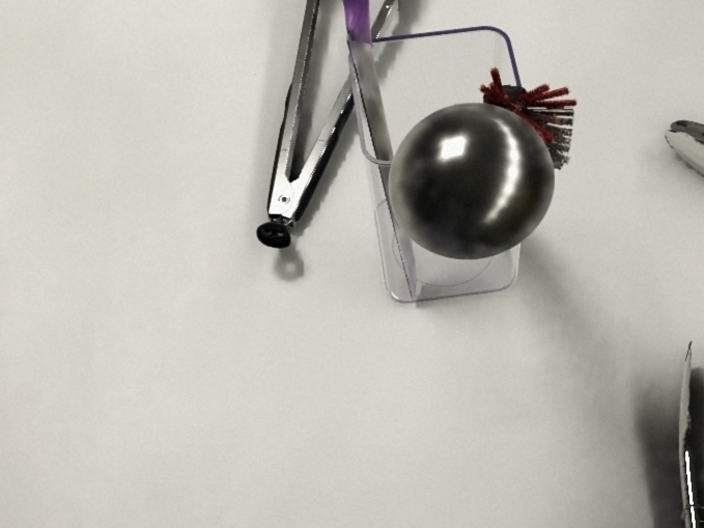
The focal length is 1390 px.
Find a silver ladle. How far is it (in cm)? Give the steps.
Pixel: (439, 186)
Opposite edges: (412, 240), (528, 123)
Span in the image = sqrt((528 - 412)**2 + (240 - 123)**2) = 165 px
Real span ~ 8.6 cm
Depth = focal length * real span / span in the image = 1390 * 8.6 / 165 = 72.4 cm
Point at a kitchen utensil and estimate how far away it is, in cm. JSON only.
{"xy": [507, 99], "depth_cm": 76.0}
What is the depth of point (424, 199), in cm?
71.5
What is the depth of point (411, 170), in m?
0.722
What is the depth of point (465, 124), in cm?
72.1
